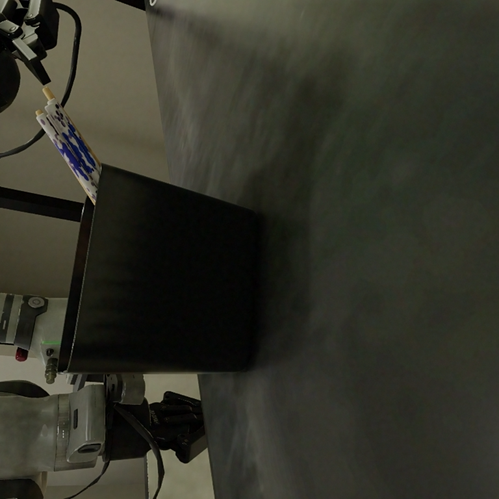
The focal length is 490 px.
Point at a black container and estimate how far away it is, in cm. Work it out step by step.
Position in the image: (186, 253)
Edges: (151, 374), (182, 187)
Apparent span = √((182 − 151)² + (374 − 187)²) = 190 px
Real span ≈ 13.4 cm
Distance from the camera = focal length × real span ÷ apparent span = 490 × 13.4 ÷ 190 = 34.6 cm
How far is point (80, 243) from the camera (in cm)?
42.4
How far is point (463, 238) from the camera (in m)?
0.20
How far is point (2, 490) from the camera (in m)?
0.55
